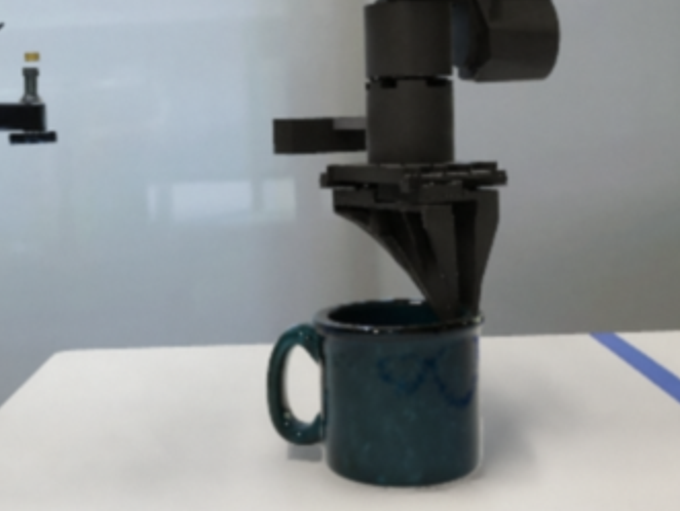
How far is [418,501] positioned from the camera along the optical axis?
0.603 metres

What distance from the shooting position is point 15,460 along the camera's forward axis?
684 millimetres

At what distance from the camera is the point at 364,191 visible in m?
0.694

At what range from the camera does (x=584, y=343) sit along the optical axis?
3.231 ft

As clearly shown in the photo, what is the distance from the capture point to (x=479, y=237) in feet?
2.207

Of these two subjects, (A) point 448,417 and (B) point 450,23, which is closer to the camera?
(A) point 448,417

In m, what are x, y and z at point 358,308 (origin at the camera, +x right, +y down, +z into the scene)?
(0.011, 0.034, 0.689)

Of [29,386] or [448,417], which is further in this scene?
[29,386]

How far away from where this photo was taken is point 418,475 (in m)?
0.618

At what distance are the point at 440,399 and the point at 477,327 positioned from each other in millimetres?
48

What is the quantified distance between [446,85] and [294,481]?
26.2cm

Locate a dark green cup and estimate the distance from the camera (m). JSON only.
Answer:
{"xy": [420, 378], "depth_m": 0.611}

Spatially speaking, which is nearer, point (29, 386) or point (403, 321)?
point (403, 321)

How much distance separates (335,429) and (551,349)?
0.380 metres

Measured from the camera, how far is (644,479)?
63.3 cm

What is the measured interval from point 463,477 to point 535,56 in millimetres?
267

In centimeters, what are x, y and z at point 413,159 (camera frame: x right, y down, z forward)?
(4.6, -6.1, 67.2)

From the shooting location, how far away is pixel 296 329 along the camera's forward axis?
0.662 m
